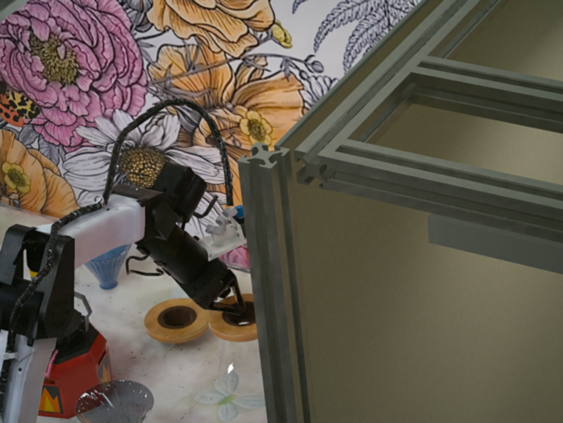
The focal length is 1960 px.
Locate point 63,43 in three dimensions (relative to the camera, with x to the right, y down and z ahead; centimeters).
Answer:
(-34.8, -26.7, 312.1)

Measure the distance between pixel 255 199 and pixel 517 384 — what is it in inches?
25.41

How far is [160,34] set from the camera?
9.859ft

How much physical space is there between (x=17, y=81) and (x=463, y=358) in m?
1.49

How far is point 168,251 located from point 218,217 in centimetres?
9.7

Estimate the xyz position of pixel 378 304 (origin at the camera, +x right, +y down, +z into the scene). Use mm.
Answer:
(85, 81, 1713)

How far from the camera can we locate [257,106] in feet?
9.78

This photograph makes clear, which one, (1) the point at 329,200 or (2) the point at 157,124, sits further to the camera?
(2) the point at 157,124

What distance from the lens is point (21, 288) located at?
2462 millimetres

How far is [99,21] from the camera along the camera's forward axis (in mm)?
3056

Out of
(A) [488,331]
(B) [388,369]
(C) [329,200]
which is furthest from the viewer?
(A) [488,331]

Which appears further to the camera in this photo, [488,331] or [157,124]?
[157,124]

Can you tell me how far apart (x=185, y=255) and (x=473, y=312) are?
0.87 m

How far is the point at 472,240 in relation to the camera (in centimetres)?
146.5

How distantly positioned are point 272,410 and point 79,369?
1238mm

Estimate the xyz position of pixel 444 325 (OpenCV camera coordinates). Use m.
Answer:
(0.154, 0.108, 1.854)

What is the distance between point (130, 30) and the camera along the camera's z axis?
303.1 centimetres

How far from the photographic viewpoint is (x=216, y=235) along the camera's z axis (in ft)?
9.05

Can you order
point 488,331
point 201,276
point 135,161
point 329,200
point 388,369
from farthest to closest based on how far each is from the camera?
point 135,161 → point 201,276 → point 488,331 → point 388,369 → point 329,200

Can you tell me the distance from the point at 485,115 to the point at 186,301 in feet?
4.93

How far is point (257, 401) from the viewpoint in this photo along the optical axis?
9.319 ft

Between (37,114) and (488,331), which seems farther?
(37,114)

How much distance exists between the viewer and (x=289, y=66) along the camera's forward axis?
2.91m
